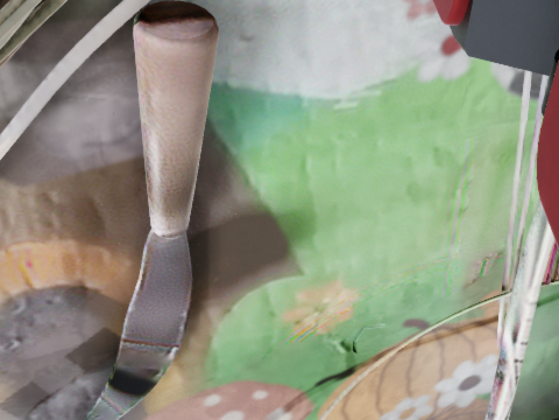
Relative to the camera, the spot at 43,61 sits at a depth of 26.1 cm.
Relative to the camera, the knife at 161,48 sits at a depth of 24.4 cm.
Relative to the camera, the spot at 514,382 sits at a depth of 40.1 cm.
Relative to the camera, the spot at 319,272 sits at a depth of 37.4 cm.
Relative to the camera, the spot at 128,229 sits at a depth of 31.8 cm.
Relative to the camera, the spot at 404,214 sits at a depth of 36.9 cm.
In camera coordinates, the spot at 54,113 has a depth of 27.4 cm.
